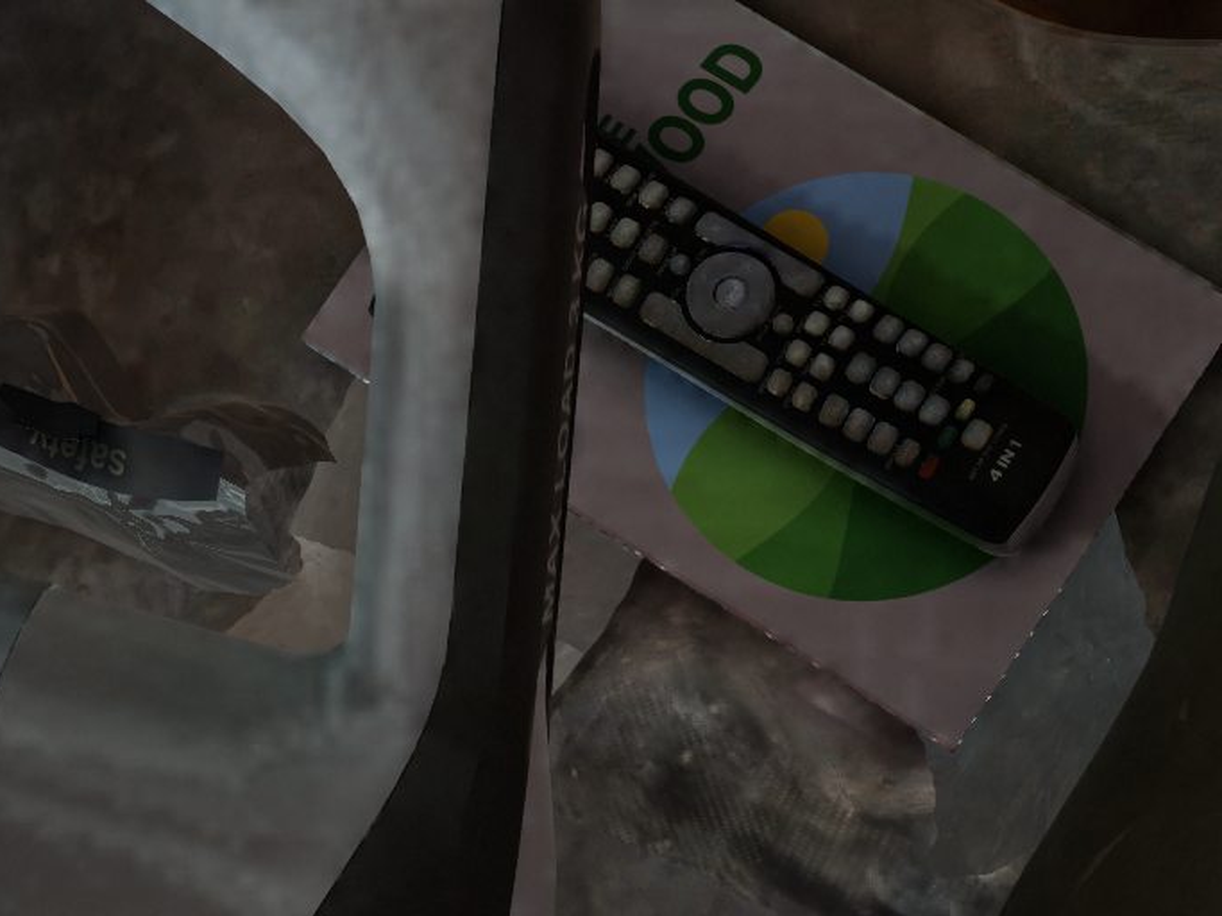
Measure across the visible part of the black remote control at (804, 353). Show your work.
Actual size: about 4.8 cm
Edge pixels: (762, 424), (848, 282)
Size in pixels = sqrt((848 - 762)^2 + (424 - 282)^2) = 166 px
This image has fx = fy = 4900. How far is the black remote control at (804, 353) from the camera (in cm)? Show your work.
Depth = focal length * actual size / size in pixels = 4900 * 4.8 / 166 = 141.7 cm
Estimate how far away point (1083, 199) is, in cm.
141.9
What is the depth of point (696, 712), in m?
1.424
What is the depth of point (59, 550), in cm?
148.5
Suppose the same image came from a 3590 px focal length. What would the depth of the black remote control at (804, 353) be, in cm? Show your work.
Depth = focal length * actual size / size in pixels = 3590 * 4.8 / 166 = 103.8 cm
